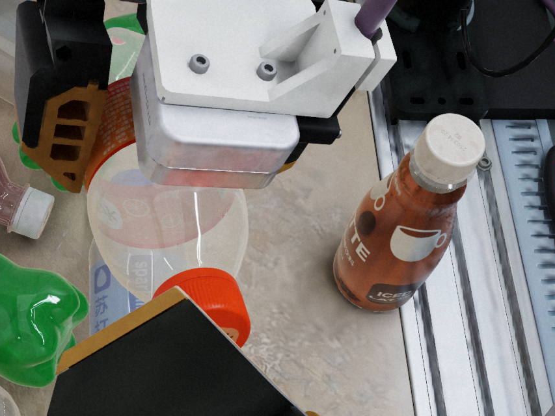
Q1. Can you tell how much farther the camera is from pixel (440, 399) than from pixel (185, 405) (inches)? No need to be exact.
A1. approximately 14 inches

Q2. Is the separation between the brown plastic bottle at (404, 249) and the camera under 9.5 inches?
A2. no

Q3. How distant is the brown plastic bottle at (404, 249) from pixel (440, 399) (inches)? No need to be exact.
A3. approximately 5 inches

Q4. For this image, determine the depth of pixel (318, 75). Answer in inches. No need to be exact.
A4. approximately 9 inches

